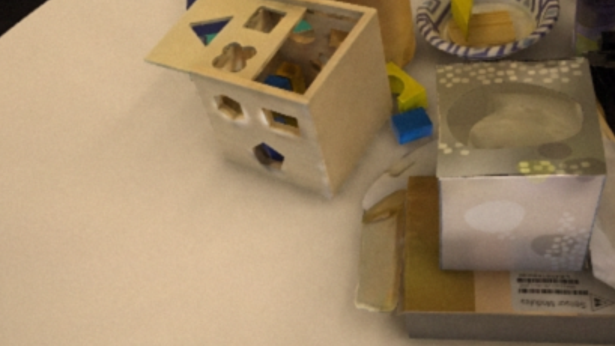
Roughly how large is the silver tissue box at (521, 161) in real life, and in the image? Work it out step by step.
Actual span ≈ 16.7 cm
Opposite edges: (520, 60), (523, 270)
Apparent span = √((523 − 520)² + (270 − 60)²) = 210 px
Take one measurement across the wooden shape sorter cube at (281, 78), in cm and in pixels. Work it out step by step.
Actual span ≈ 25.5 cm
Opposite edges: (164, 35), (387, 117)
Apparent span = √((387 − 164)² + (117 − 35)²) = 238 px
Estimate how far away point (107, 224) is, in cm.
84.4
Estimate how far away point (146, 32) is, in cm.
106.1
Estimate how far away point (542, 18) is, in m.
0.84
